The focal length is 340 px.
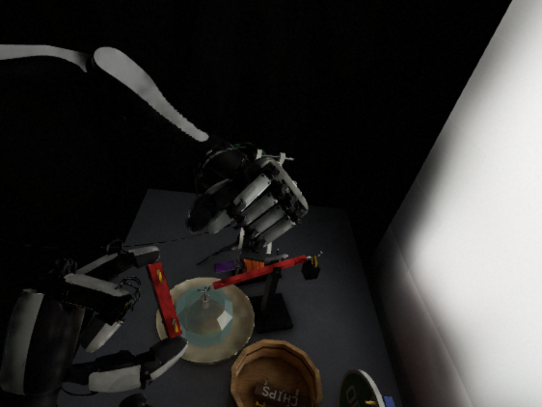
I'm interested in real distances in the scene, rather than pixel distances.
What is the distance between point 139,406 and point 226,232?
2.114 ft

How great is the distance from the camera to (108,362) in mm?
315

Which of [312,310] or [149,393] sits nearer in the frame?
[149,393]

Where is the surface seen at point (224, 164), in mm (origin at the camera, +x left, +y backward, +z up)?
(82, -590, 66)

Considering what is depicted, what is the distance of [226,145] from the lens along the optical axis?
59.4 centimetres

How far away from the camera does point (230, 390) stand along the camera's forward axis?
501 mm

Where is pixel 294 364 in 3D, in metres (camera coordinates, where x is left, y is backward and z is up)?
(-0.042, -0.594, -0.290)

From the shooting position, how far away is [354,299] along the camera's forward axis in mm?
779

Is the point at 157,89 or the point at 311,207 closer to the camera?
the point at 157,89

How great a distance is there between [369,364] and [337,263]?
262mm

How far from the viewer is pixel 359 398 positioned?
486 millimetres

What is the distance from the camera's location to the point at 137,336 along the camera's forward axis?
0.619m

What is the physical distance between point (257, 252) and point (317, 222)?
1.597 feet

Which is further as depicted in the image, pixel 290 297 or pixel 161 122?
pixel 290 297

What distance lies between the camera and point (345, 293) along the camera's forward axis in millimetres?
788

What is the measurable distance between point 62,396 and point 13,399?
34.3 cm

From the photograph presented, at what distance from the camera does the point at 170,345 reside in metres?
0.343
